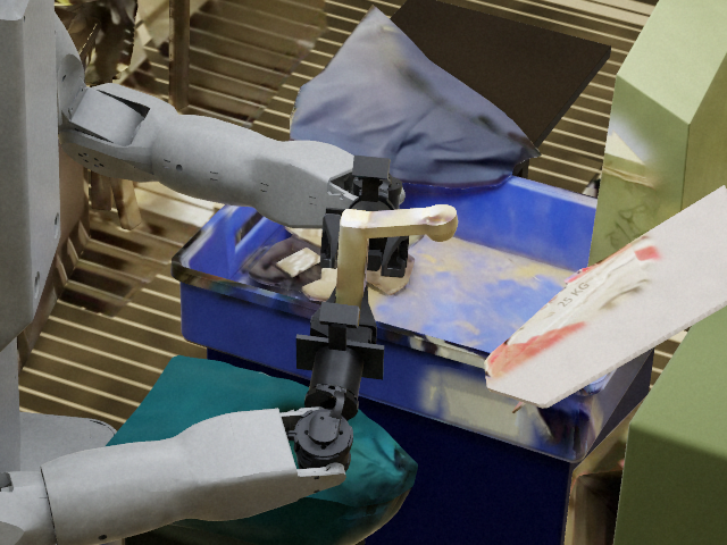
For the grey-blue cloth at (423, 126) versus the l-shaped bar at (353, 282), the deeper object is the grey-blue cloth.
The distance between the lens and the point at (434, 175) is 12.3 feet.
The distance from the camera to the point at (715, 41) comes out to 11.1 feet.
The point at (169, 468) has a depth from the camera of 9.7 feet.
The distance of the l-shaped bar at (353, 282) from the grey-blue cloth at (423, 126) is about 2.3 feet.
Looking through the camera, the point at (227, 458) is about 9.7 feet away.
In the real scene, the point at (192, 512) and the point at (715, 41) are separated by 3.1 feet, point to point.
